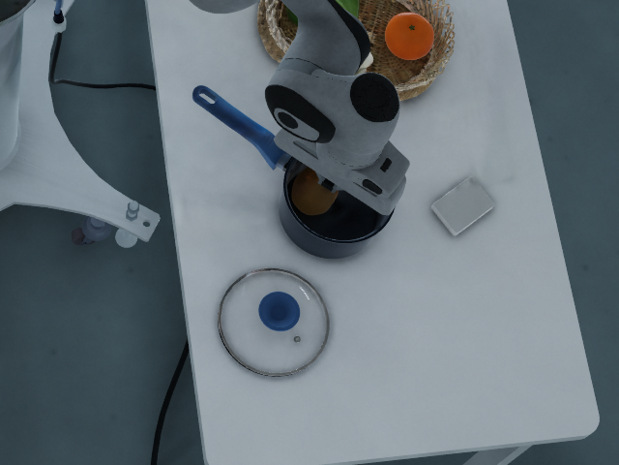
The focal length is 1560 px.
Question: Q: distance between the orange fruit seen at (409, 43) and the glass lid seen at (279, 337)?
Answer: 0.5 m.

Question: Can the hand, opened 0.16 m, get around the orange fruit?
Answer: Yes.

